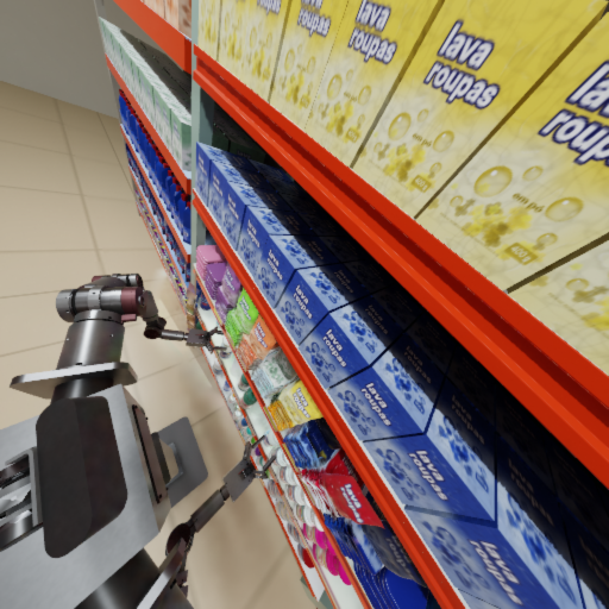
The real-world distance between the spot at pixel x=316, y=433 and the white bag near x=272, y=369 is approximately 10.7 in.
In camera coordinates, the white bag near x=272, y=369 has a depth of 28.0 in.
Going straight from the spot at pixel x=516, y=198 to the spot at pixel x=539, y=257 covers 2.5 in.
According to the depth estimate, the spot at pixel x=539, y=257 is 6.9 in from the camera.
